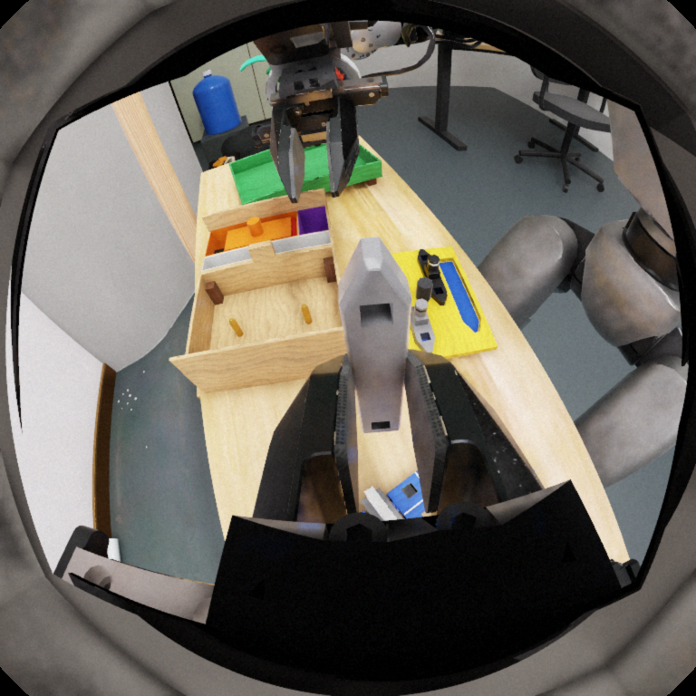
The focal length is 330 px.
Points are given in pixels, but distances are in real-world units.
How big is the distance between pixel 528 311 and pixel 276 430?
386 millimetres

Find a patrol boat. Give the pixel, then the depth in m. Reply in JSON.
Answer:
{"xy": [420, 312], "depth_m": 0.255}

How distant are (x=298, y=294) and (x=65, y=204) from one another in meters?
0.862

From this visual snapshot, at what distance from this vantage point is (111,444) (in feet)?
3.075

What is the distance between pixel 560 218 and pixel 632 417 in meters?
0.250

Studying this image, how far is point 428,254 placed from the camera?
0.309 m

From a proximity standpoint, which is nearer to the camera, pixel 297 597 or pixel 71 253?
pixel 297 597

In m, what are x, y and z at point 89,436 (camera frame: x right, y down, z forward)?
(-0.895, 0.306, 0.848)

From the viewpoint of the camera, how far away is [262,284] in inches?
12.34

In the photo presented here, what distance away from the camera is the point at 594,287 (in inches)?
10.76

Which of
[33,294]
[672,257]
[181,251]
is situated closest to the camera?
[672,257]

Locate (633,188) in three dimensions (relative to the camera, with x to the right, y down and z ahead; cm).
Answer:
(25.4, -14.2, 18.6)

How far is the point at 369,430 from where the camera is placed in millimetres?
132

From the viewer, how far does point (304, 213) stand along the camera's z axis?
32.5 centimetres

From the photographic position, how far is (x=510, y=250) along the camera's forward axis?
13.75 inches

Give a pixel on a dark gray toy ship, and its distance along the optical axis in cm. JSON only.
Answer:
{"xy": [439, 294], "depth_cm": 28.2}

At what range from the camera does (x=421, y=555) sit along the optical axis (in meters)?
0.022

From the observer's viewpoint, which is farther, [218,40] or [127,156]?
[127,156]

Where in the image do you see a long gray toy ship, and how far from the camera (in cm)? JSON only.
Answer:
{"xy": [378, 353], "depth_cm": 8.7}

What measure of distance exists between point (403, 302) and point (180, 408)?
3.647 ft
